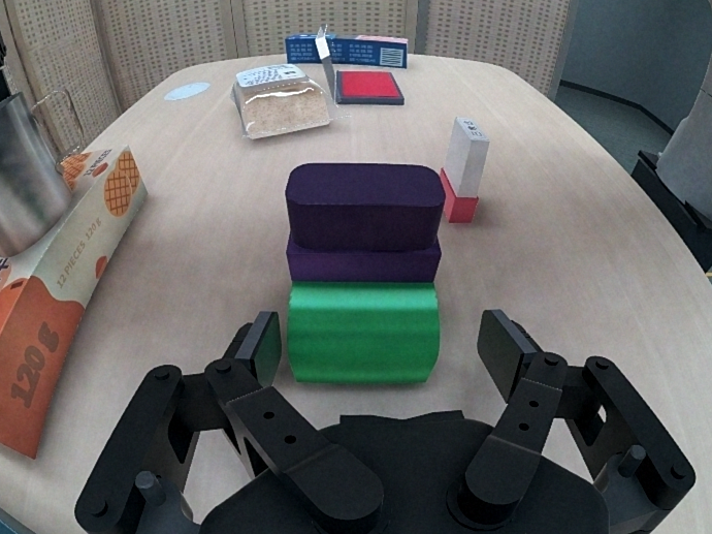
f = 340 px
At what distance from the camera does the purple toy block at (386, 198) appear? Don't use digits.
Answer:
one hundred seventeen millimetres
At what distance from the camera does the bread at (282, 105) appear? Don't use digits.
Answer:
two hundred eighty-nine millimetres
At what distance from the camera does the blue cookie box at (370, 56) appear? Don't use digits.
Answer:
four hundred eighty-six millimetres
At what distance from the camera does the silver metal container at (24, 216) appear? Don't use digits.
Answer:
one hundred twenty-four millimetres
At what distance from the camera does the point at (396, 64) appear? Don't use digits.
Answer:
four hundred ninety millimetres
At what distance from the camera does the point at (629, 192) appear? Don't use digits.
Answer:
two hundred eighty millimetres
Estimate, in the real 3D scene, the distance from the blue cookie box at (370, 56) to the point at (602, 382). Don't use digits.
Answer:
five hundred sixty-three millimetres
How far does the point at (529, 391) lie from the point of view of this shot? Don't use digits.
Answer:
seventy-three millimetres
